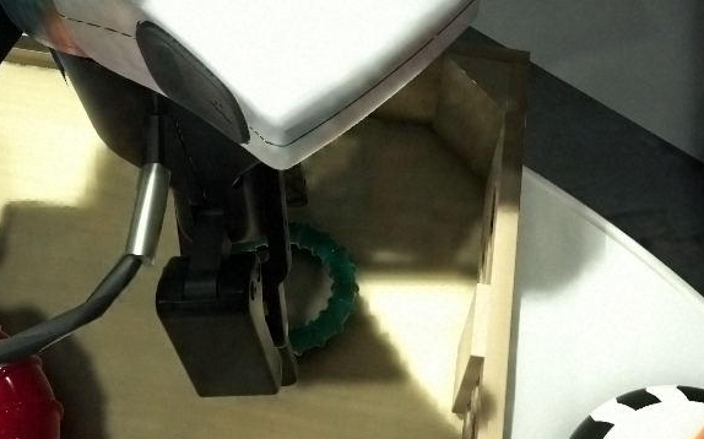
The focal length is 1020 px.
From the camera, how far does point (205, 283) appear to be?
0.291 metres

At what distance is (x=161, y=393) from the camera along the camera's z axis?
1.306ft

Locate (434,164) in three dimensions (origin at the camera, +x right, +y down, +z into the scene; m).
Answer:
(0.038, -0.025, 0.468)

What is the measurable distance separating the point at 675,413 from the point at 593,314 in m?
0.064

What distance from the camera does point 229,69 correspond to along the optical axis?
0.206 meters

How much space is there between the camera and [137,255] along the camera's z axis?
0.233 meters

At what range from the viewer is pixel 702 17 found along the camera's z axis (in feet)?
5.504

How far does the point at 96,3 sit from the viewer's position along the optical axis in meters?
0.221

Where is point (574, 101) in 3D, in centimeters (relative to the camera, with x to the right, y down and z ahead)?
(42.5, -22.6, 194.6)

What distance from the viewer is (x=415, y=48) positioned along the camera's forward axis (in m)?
0.219

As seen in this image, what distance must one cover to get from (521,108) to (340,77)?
0.228 m

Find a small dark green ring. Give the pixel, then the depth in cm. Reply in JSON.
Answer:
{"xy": [301, 336], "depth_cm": 40.3}

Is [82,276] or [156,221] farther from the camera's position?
[82,276]

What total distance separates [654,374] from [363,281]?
12.6cm

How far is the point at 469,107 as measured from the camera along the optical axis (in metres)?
0.445

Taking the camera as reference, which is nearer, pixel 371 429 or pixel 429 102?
pixel 371 429

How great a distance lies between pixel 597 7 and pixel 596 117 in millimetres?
220
